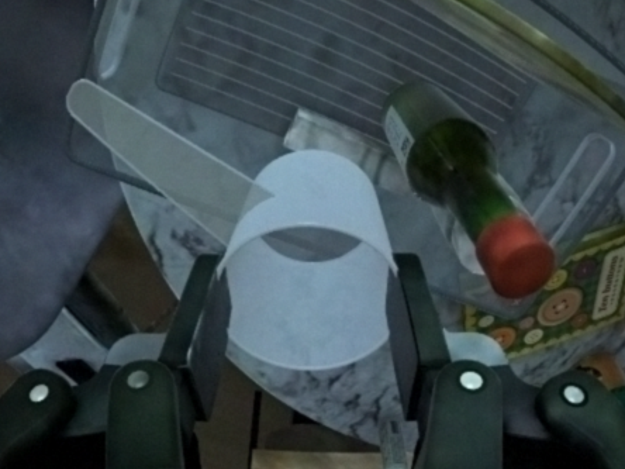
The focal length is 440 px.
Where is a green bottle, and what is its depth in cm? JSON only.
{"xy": [434, 145], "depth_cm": 19.9}
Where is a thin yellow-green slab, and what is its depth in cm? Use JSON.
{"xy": [465, 2], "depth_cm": 11.8}
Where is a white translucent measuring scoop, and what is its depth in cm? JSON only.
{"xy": [306, 272], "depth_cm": 15.4}
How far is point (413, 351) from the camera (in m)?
0.081
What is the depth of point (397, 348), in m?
0.098
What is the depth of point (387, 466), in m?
0.423
